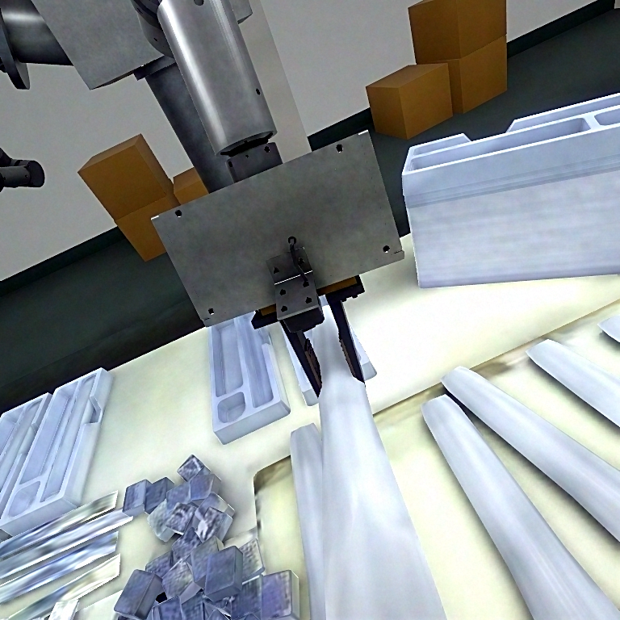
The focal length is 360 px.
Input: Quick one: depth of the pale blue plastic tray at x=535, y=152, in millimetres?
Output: 375 mm
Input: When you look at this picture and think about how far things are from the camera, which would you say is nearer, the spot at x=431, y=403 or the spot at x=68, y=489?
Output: the spot at x=431, y=403
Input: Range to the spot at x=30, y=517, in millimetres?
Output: 451 mm
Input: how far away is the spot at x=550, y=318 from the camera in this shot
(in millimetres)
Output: 423 mm
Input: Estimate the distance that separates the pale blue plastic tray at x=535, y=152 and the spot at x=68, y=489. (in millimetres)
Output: 670 mm
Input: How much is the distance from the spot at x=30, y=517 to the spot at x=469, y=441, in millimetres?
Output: 525 mm
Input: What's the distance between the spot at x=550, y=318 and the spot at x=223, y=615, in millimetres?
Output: 442 mm
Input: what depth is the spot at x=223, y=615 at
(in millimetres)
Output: 289 mm
